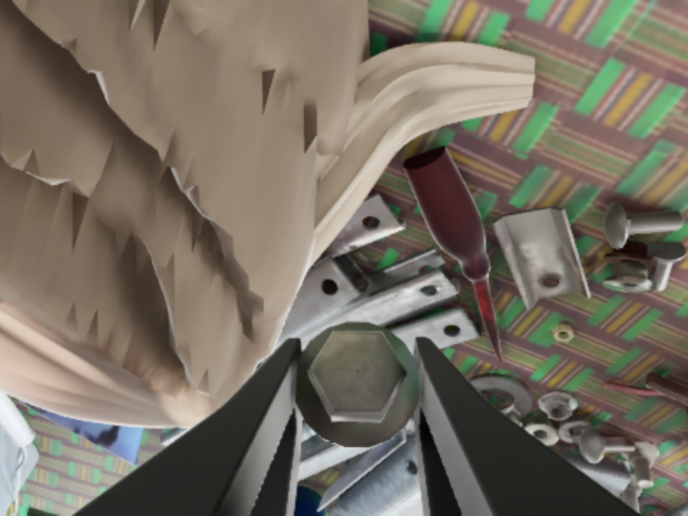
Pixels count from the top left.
* **the small bracket at x=542, y=248 z distance from camera:** 12.0 inches
* **measured depth of the spot at pixel x=119, y=33:** 5.6 inches
* **the grey steel bolt at x=664, y=220 depth (from camera):** 10.5 inches
* **measured depth of the spot at pixel x=440, y=116:** 9.7 inches
* **the loose nut at x=564, y=430 depth:** 15.2 inches
* **camera-to-spot at pixel x=182, y=445 distance:** 2.7 inches
* **the grey hex bolt at x=369, y=377 z distance from camera:** 3.8 inches
* **the dark red screwdriver at x=465, y=235 observed depth:** 11.2 inches
